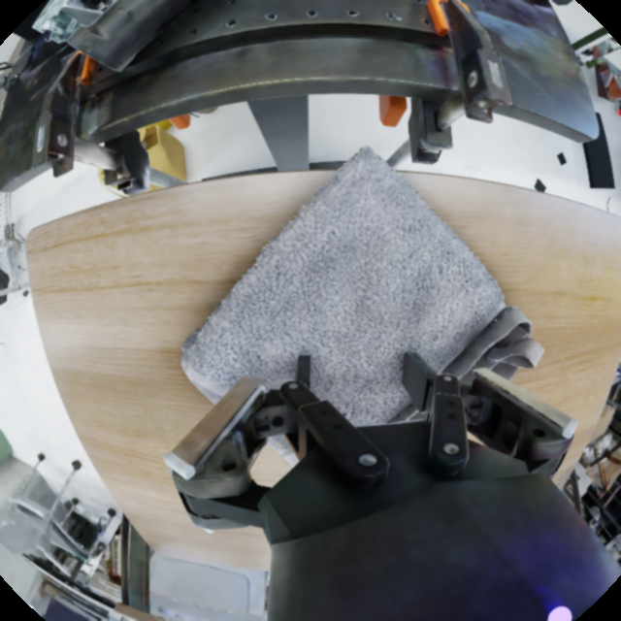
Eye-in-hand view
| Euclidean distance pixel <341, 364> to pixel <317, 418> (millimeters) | 79 |
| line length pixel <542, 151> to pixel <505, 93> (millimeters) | 1198 |
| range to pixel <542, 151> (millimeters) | 738 |
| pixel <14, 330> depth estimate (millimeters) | 920 |
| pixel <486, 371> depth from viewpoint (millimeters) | 114 |
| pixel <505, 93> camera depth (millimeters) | 89 |
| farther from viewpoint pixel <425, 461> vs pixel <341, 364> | pixel <341, 364> |
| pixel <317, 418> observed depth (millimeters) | 88 |
